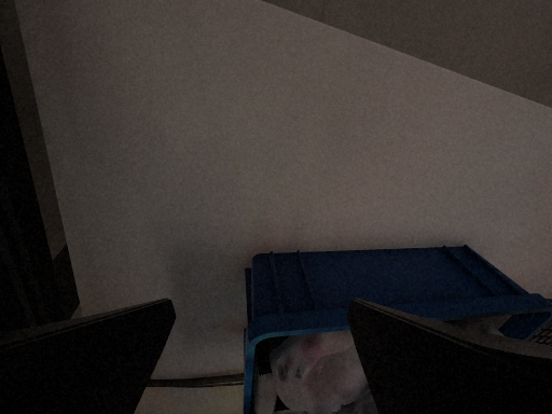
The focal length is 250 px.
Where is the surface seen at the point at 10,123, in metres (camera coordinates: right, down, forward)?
(-0.171, -0.054, 0.159)

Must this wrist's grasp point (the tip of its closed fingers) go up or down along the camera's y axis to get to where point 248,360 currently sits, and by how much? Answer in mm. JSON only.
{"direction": "down", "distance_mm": 73}

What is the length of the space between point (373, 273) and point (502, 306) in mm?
102

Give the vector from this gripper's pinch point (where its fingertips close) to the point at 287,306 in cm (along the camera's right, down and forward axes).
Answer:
(1.5, 3.6, 8.9)

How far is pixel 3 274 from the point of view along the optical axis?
0.171m

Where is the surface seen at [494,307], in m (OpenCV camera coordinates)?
(0.179, 0.083, 0.203)

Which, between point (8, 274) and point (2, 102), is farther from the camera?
point (8, 274)

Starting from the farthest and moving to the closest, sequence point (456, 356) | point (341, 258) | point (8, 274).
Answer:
point (341, 258) → point (8, 274) → point (456, 356)

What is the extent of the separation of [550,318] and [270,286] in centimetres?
25.2

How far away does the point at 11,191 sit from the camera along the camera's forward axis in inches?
6.65

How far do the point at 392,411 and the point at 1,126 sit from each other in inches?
9.58

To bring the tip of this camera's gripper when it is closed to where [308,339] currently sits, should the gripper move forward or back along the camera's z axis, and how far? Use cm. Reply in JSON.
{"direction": "forward", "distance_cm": 8.5}

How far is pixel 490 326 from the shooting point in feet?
0.715

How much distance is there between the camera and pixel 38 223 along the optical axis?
202mm

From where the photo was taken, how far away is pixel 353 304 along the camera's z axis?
98mm

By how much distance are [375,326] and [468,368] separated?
3.7cm

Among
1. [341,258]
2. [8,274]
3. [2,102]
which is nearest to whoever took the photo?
[2,102]

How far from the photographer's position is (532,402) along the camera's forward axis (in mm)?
32

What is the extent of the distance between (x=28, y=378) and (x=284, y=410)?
273 millimetres

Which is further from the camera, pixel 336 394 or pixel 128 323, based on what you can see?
pixel 336 394

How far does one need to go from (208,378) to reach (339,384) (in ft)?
0.839

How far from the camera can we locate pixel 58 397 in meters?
0.051

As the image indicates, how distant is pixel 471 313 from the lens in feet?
0.645

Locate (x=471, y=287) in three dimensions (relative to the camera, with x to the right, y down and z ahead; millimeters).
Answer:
(180, 74, 228)

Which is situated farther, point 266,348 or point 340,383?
point 266,348

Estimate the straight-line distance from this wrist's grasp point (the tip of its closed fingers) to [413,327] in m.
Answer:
0.062

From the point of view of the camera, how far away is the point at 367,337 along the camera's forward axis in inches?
3.31
